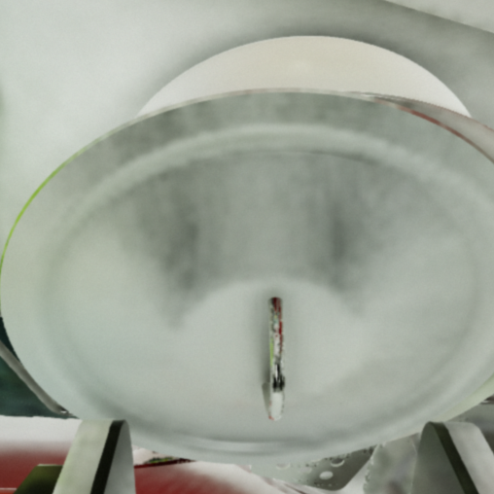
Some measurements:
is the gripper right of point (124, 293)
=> yes
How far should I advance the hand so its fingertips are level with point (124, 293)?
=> 0.016 m
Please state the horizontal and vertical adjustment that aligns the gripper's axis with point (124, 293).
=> left: 0.025 m; up: 0.020 m
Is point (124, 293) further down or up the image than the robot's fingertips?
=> up
